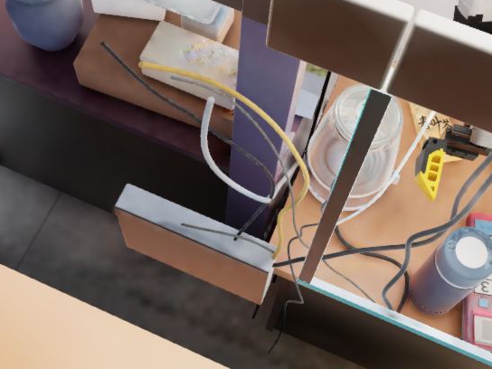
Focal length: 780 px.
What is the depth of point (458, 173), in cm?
116.4
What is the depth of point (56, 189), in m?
1.562
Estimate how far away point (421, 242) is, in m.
0.849
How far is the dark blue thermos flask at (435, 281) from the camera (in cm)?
94.2
